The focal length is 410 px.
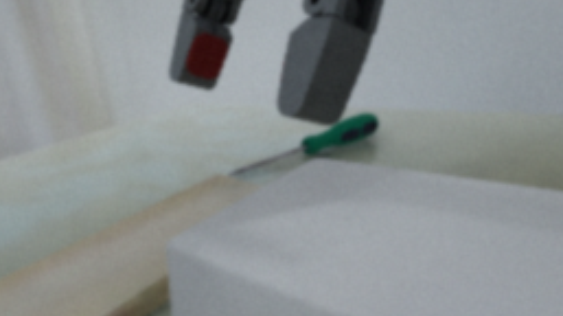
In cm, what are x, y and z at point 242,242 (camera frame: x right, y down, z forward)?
(-1.1, 2.2, 10.4)

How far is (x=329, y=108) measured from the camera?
0.773 ft

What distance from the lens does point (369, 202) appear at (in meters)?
0.126

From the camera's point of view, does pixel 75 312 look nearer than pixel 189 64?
Yes

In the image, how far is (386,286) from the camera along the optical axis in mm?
86

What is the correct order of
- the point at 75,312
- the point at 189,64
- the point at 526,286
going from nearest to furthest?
the point at 526,286 → the point at 75,312 → the point at 189,64

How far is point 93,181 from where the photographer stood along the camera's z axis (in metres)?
0.408

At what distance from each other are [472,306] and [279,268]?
0.037 m

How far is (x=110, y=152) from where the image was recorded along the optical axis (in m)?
0.514

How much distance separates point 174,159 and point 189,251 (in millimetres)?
388

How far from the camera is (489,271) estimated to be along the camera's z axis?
0.092 meters

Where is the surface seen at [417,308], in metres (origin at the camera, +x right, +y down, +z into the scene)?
(0.024, 0.028, 0.080)

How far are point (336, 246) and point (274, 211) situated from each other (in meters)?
0.026

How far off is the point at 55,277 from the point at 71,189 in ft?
0.669

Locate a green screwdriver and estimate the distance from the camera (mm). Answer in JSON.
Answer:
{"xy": [338, 137], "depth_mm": 472}

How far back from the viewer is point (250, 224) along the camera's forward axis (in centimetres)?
11.3

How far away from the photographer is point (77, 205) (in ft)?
1.136
